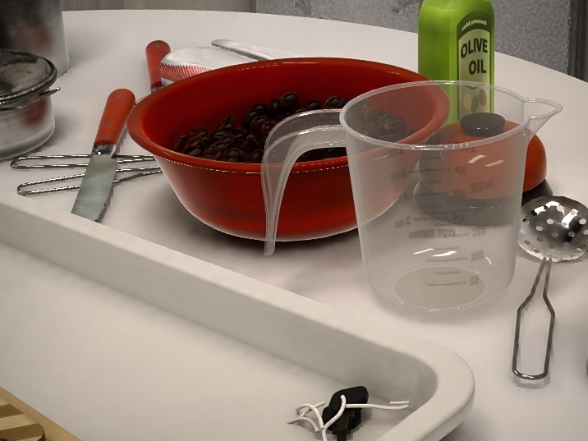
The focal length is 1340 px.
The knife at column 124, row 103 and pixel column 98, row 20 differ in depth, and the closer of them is the knife at column 124, row 103.
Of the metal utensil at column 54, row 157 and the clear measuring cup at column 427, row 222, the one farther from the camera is the metal utensil.
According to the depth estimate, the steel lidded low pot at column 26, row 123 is seventy-nine centimetres from the camera.
